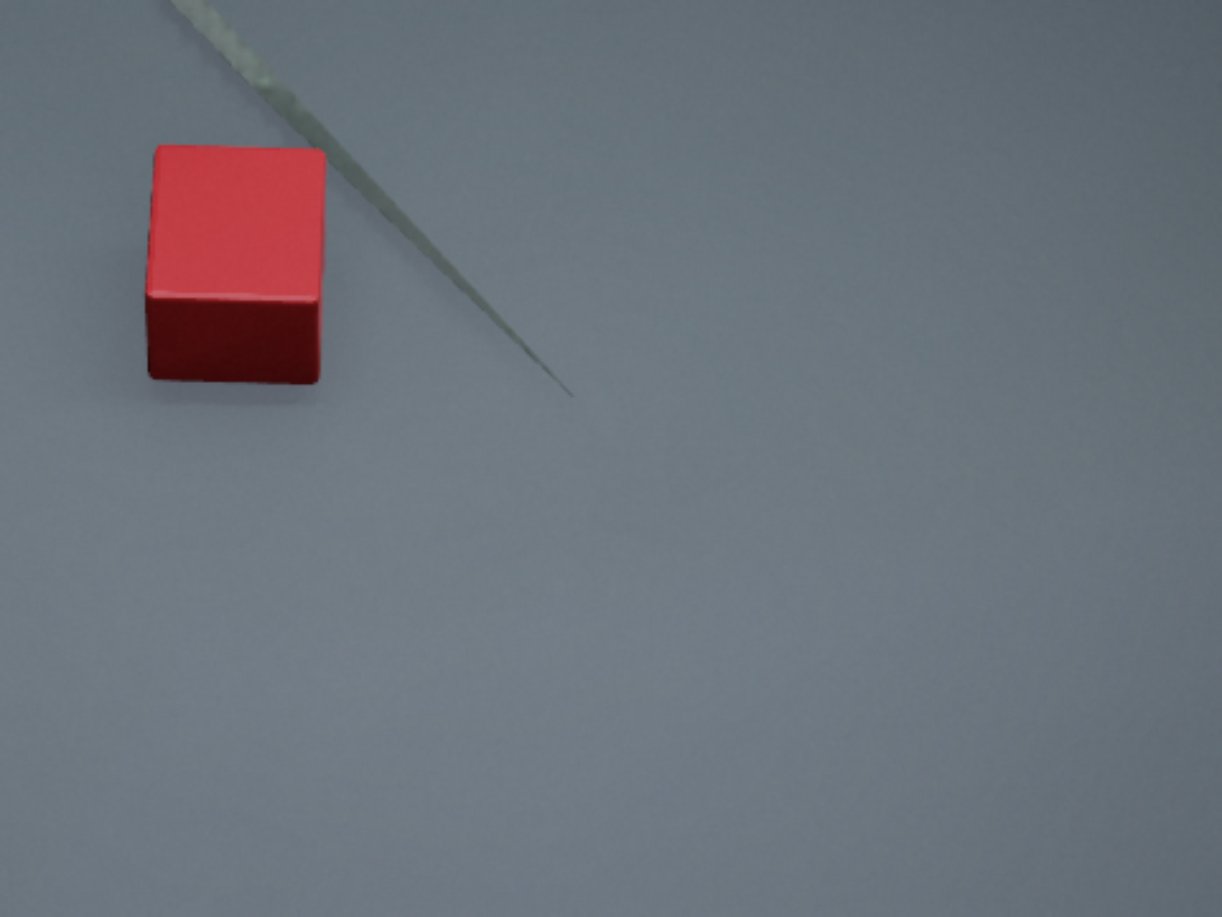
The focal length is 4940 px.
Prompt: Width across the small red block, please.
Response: 1 inch

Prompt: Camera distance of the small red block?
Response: 27 inches

